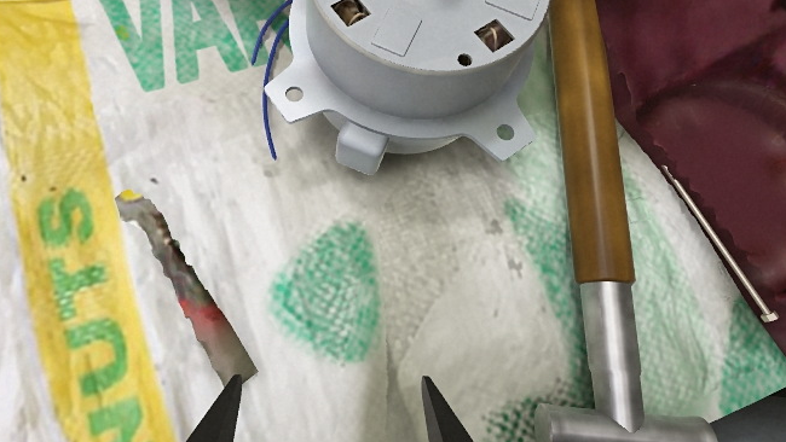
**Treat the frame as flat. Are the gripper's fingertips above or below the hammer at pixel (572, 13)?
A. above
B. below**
B

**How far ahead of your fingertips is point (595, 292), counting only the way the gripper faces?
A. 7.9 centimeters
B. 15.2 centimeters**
A

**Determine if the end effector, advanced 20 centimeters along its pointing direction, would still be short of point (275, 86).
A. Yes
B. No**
B

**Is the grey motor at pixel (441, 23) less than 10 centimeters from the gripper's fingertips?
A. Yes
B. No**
B

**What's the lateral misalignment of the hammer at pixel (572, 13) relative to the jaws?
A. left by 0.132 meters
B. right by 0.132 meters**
B

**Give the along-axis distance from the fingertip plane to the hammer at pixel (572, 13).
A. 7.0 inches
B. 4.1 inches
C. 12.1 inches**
A

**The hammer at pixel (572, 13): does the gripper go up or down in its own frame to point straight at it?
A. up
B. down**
A

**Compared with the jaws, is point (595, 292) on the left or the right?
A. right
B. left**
A

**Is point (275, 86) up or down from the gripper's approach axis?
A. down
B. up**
B

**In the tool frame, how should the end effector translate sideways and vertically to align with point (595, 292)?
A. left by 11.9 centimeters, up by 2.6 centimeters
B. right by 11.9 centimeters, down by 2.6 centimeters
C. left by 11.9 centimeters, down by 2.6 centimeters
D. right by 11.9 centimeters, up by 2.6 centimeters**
B

